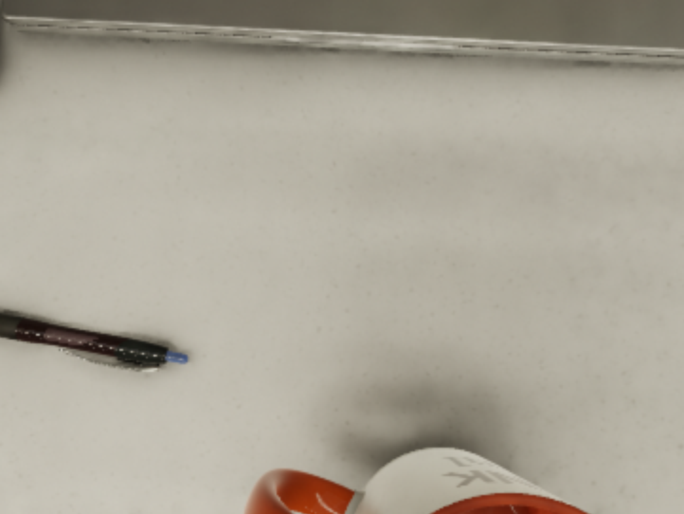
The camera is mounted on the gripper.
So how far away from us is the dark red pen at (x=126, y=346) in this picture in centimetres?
24.9 centimeters

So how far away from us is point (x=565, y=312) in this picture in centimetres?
25.6 centimeters

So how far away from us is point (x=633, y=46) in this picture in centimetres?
26.2 centimeters

